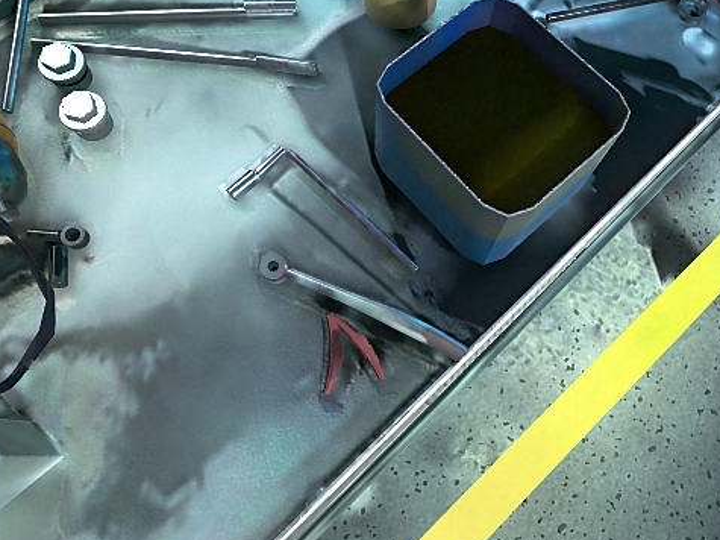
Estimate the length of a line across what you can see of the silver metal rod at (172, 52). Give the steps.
Physical size ≈ 26.6 cm
Edges: (31, 39), (318, 67)
Size in the image = √((318 − 31)² + (67 − 39)²) = 288 px
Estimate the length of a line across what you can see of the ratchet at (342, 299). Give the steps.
Physical size ≈ 19.8 cm
Edges: (260, 262), (463, 355)
Size in the image = √((463 − 260)² + (355 − 262)²) = 223 px
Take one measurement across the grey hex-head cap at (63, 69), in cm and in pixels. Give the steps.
Physical size ≈ 4.1 cm
Edges: (53, 83), (80, 48)
Size in the image = √((80 − 53)² + (83 − 48)²) = 44 px
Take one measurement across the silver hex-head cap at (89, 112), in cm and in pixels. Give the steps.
Physical size ≈ 3.9 cm
Edges: (72, 130), (103, 99)
Size in the image = √((103 − 72)² + (130 − 99)²) = 44 px
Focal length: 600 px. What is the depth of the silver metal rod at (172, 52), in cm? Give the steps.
Depth = focal length × physical size ÷ size in the image = 600 × 26.6 ÷ 288 = 55.4 cm
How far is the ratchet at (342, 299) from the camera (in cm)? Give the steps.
Depth = focal length × physical size ÷ size in the image = 600 × 19.8 ÷ 223 = 53.3 cm
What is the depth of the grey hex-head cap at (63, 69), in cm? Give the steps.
Depth = focal length × physical size ÷ size in the image = 600 × 4.1 ÷ 44 = 55.9 cm
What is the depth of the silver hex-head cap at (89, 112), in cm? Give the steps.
Depth = focal length × physical size ÷ size in the image = 600 × 3.9 ÷ 44 = 53.2 cm
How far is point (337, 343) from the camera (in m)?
0.53
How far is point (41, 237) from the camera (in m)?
0.52
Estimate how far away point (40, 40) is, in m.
0.57
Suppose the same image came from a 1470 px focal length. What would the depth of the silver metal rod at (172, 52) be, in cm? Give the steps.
Depth = focal length × physical size ÷ size in the image = 1470 × 26.6 ÷ 288 = 135.8 cm
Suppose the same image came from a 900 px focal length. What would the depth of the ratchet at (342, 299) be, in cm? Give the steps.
Depth = focal length × physical size ÷ size in the image = 900 × 19.8 ÷ 223 = 79.9 cm
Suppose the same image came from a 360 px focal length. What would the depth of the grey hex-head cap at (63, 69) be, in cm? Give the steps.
Depth = focal length × physical size ÷ size in the image = 360 × 4.1 ÷ 44 = 33.5 cm
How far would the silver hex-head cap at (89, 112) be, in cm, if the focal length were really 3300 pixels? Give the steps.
Depth = focal length × physical size ÷ size in the image = 3300 × 3.9 ÷ 44 = 292.5 cm
